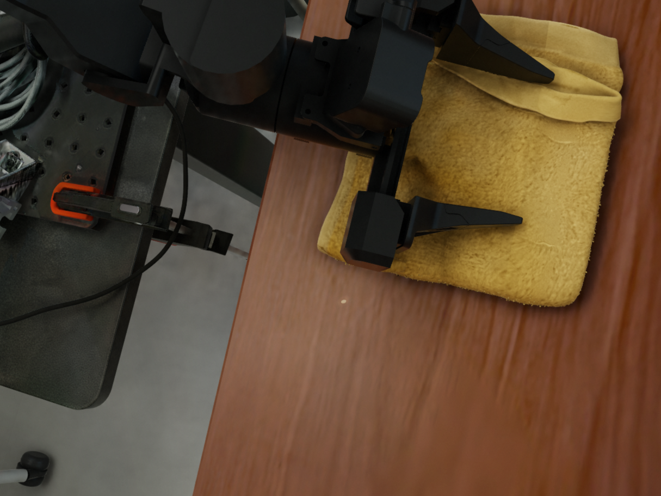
Operator: point (59,382) vs point (301,351), which is further away
1) point (301,351)
2) point (59,382)
Robot: 2
Operator: How much distance separates the camera from point (477,197)?
1) 0.889 meters
2) 0.458 meters
Robot: 2
Operator: Estimate the distance that separates point (614,196) and point (477,197).
1) 0.086 meters
2) 0.147 meters
Robot: 1
Operator: i need the depth for point (470,175)
1) 0.458 meters
2) 0.941 meters
3) 1.935 meters
Robot: 1
